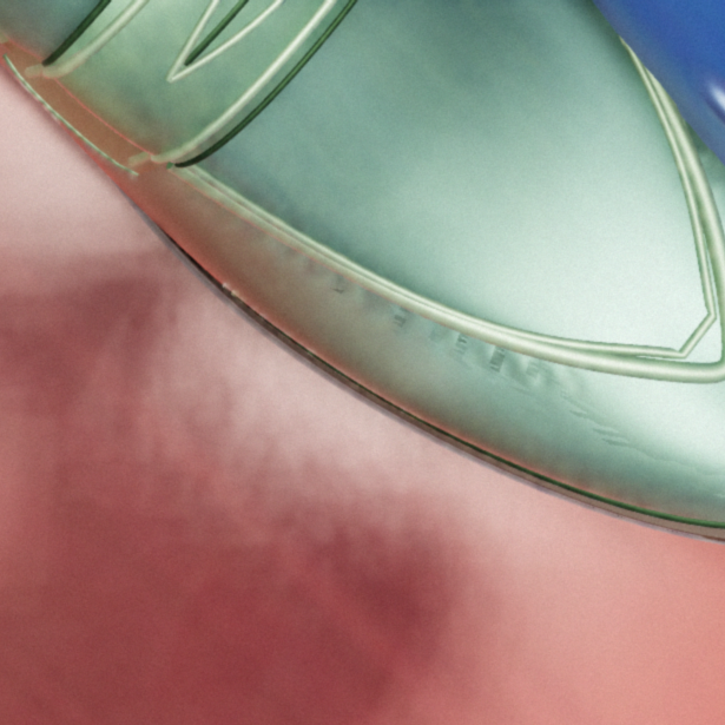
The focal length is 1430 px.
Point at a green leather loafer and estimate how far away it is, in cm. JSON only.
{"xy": [459, 223], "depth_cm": 23.9}
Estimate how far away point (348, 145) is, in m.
0.228
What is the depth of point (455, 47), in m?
0.232
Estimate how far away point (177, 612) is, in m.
0.280
